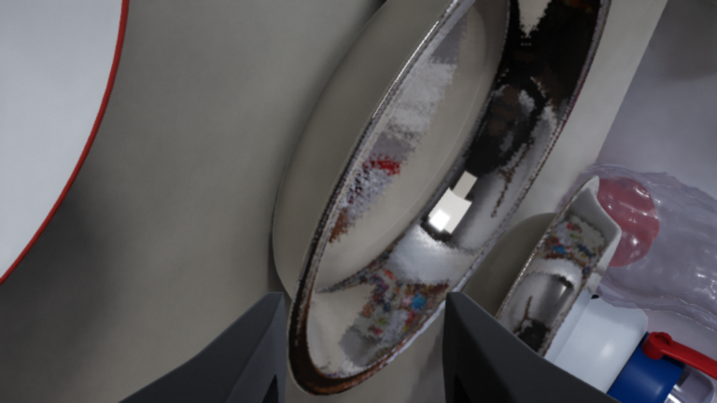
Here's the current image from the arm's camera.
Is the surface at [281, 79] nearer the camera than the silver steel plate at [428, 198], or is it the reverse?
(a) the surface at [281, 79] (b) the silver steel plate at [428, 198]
(a)
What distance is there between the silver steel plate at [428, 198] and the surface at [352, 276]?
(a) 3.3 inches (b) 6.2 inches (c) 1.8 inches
(c)
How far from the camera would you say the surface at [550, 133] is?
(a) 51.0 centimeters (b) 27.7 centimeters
(b)
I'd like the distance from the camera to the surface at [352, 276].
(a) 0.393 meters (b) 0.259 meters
(b)
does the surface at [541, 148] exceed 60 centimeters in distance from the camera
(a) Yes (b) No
(b)
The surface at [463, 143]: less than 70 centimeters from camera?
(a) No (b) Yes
(b)
